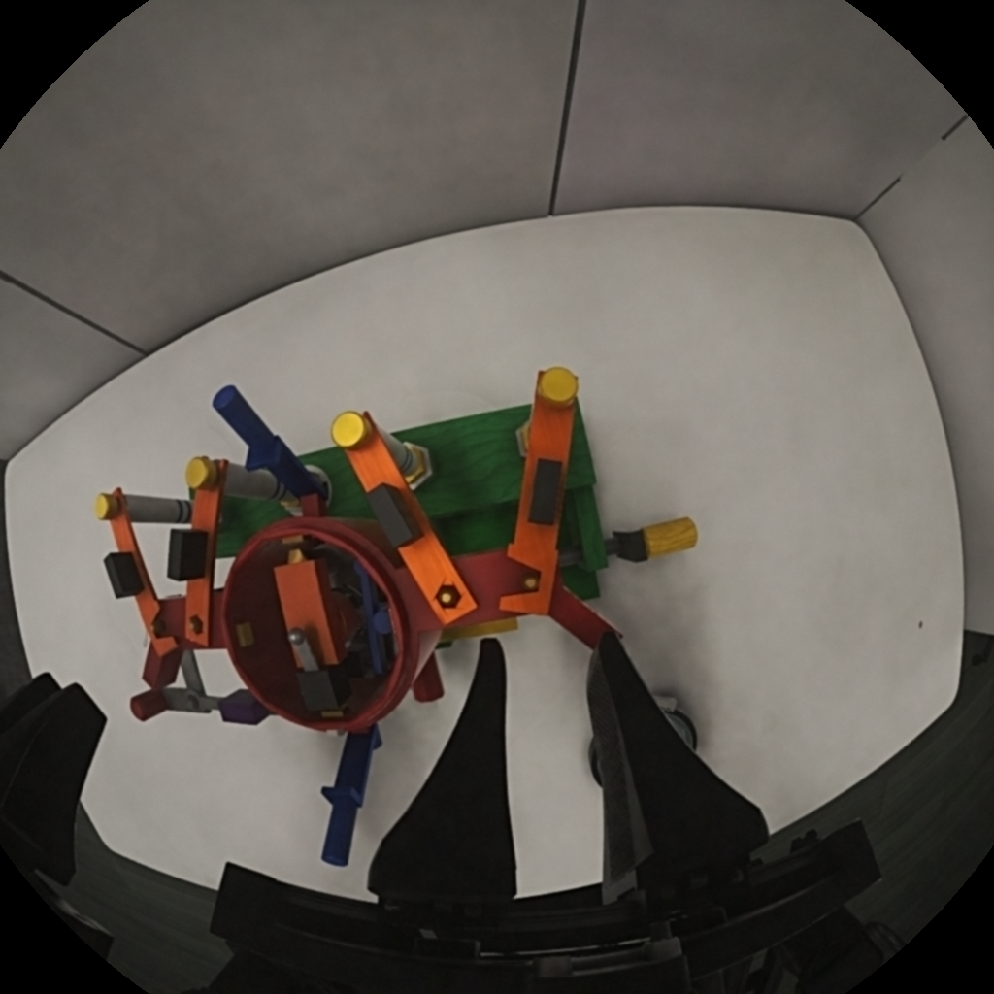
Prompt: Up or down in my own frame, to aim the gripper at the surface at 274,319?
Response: Up

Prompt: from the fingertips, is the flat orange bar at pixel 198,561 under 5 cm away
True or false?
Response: False

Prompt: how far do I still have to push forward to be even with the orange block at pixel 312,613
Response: 1.5 cm

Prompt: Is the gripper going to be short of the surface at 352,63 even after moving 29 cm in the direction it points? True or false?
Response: False

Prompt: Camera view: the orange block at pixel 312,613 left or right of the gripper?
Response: Left

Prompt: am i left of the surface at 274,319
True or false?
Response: False

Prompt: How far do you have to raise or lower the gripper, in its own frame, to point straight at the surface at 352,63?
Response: Up: 22.7 cm

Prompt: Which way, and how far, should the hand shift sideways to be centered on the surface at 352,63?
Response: Left: 8.7 cm

